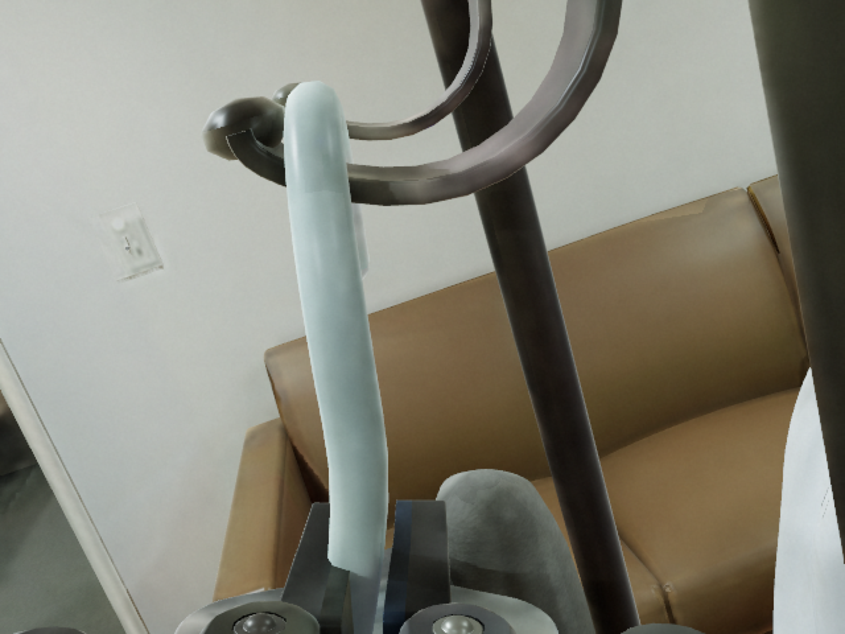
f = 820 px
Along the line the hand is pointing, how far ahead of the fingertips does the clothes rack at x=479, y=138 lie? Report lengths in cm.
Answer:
14.6 cm
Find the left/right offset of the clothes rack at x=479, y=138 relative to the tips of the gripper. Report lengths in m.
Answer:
right 0.025 m
